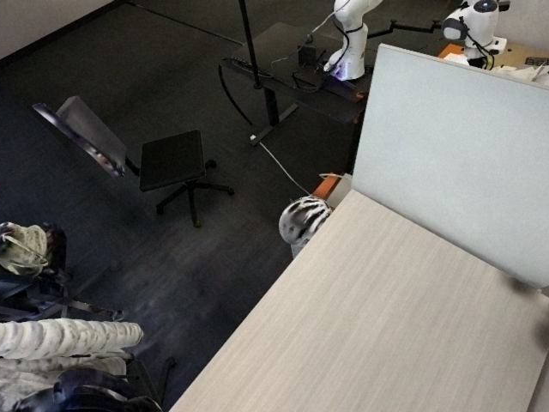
[request] Measure how far the pedestal near 324,185 and the spot at pixel 245,205 are from each other. I need it in feet. Roughly is fine.
[reply] around 3ft
[request] Measure how far the empty office chair near 74,115 and the white crumpled sheet near 529,75 are from each other. I need it in feet. Roughly is fine.
[reply] around 7ft
[request] Measure how far the spot at pixel 200,231 and the spot at pixel 214,186 are from each other. I need it in feet. Roughly is fine.
[reply] around 1ft
[request] Measure how far the spot at pixel 509,296 and the spot at pixel 400,296 are from each other. I need it in feet. Roughly is fine.
[reply] around 1ft
[request] Measure how far the spot at pixel 87,372 and the spot at pixel 521,196 are from each other. I need it in feet. Roughly is fine.
[reply] around 4ft
[request] Which object, the white crumpled sheet near 529,75 or the spot at pixel 87,372, has more distance to the camera?
[reply] the white crumpled sheet near 529,75
[request] i need the depth for the empty office chair near 74,115
I need it in feet. Roughly is fine.
[reply] around 4ft
